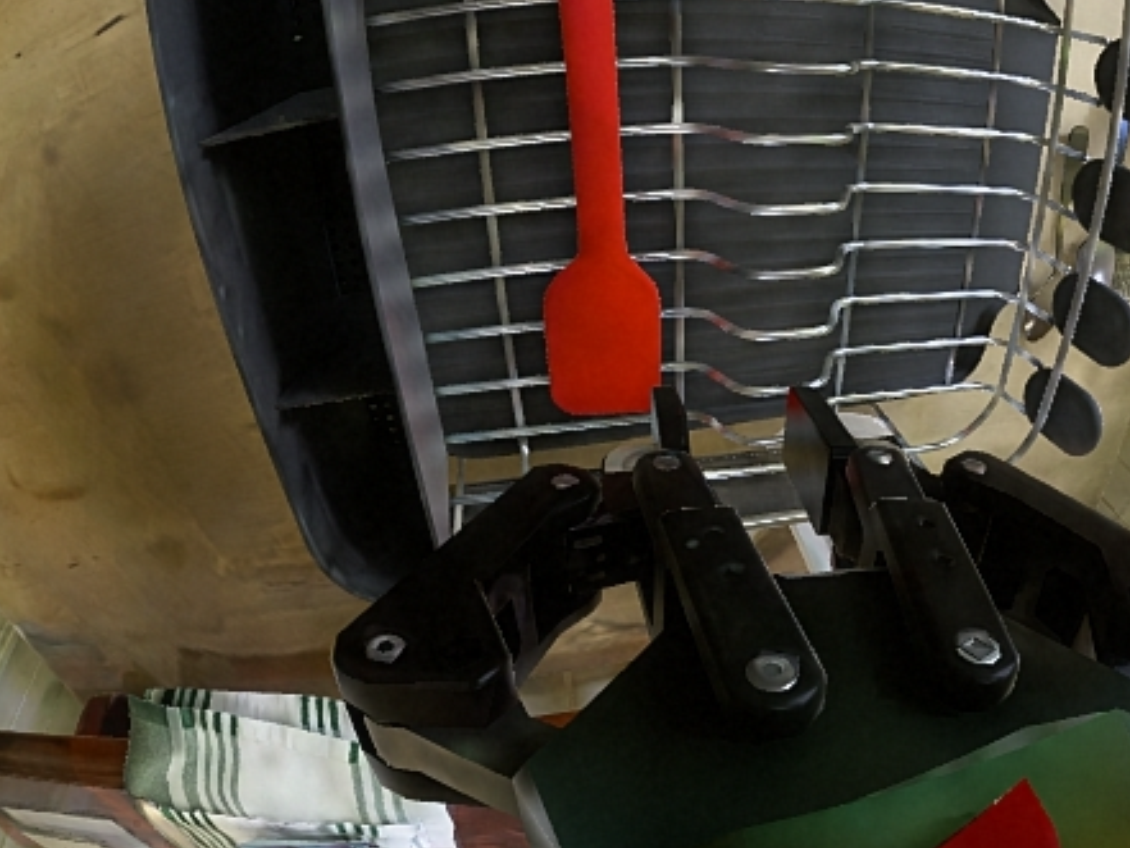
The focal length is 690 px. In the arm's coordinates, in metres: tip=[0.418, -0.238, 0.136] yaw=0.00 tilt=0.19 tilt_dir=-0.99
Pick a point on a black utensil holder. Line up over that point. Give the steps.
Black utensil holder: pixel (224, 3)
Spot straight below the gripper: (629, 205)
Gap right in the picture ≈ -0.144 m
Gap up in the picture ≈ 0.112 m
Picture right, in the arm's axes = (cos(yaw), sin(yaw)) = (cos(0.00), sin(0.00)) = (1.000, 0.000)
Picture up, in the arm's axes = (-sin(yaw), cos(yaw)) = (0.000, 1.000)
Move = gap right × picture right + gap up × picture up = -0.144 × (1.000, 0.000) + 0.112 × (0.000, 1.000) = (-0.144, 0.112) m
Target = tip + move = (0.418, -0.238) + (-0.144, 0.112) = (0.274, -0.126) m
Distance to move = √((-0.144)² + 0.112²) = 0.182 m
Lined up before moving (within 0.02 m)? 0.182 ≥ 0.02, so no
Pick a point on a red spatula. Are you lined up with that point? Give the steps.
Red spatula: pixel (621, 334)
Spot straight below the gripper: (629, 205)
Gap right in the picture ≈ -0.008 m
Gap up in the picture ≈ -0.055 m
Picture right, in the arm's axes = (cos(yaw), sin(yaw)) = (cos(0.00), sin(0.00)) = (1.000, 0.000)
Picture up, in the arm's axes = (-sin(yaw), cos(yaw)) = (0.000, 1.000)
Move = gap right × picture right + gap up × picture up = -0.008 × (1.000, 0.000) + (-0.055) × (0.000, 1.000) = (-0.008, -0.055) m
Target = tip + move = (0.418, -0.238) + (-0.008, -0.055) = (0.410, -0.293) m
Distance to move = √((-0.008)² + (-0.055)²) = 0.056 m
Lined up (within 0.02 m)? 0.056 ≥ 0.02, so no
